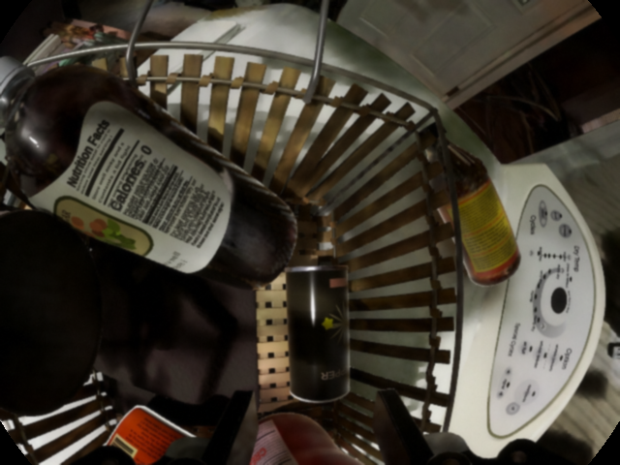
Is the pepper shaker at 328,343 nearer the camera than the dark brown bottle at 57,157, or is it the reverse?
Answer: the dark brown bottle
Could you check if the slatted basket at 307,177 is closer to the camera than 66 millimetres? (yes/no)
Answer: no
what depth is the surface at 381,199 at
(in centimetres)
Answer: 15.8 centimetres
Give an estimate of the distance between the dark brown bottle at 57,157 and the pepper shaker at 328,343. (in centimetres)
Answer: 15.7 centimetres
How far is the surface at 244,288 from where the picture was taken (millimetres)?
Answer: 128 millimetres
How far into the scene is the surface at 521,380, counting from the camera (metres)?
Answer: 0.179 metres
